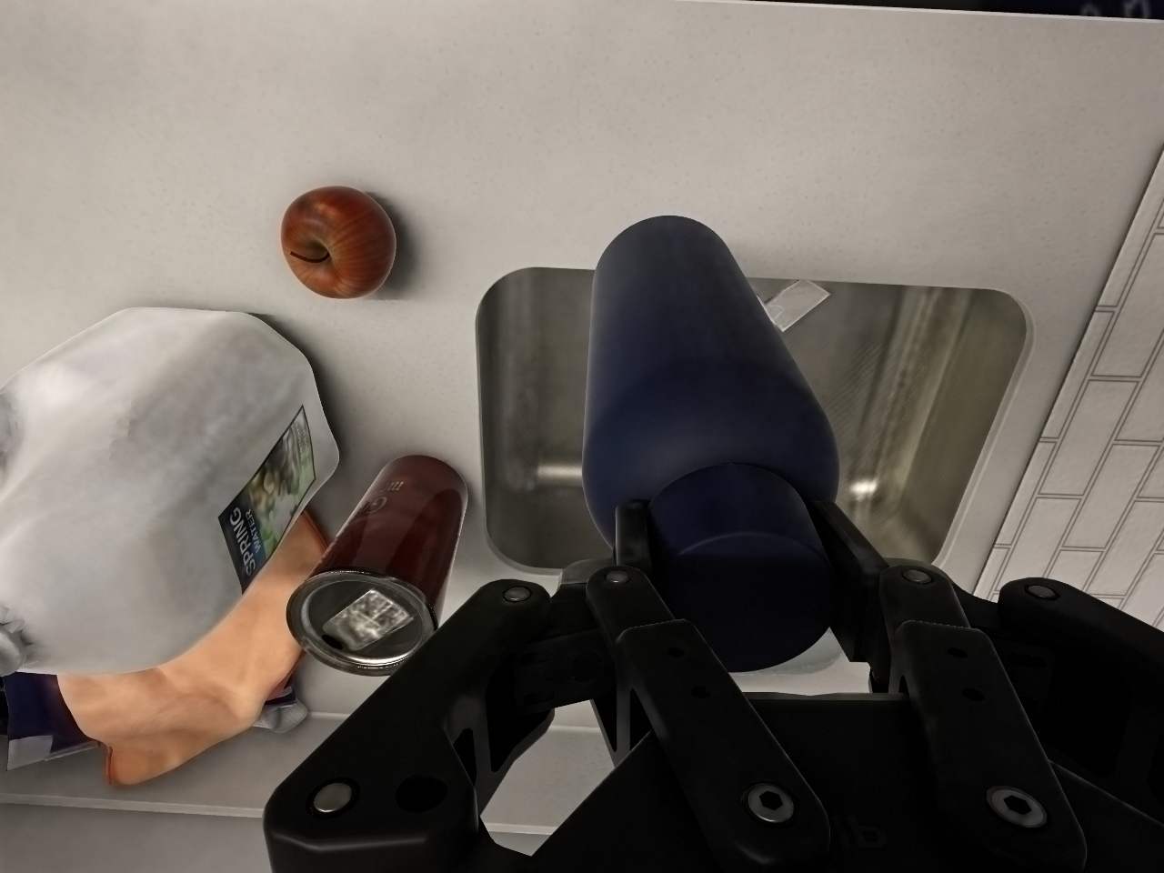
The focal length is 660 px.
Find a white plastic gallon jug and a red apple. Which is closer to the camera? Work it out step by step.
White plastic gallon jug: at (147, 441), depth ≈ 32.1 cm
Red apple: at (322, 224), depth ≈ 36.4 cm
Compare the depths: 32.1 < 36.4
Answer: white plastic gallon jug
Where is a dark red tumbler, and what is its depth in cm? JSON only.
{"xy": [421, 547], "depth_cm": 42.0}
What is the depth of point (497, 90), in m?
0.38
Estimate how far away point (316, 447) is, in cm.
46.3
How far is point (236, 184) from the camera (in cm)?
41.3
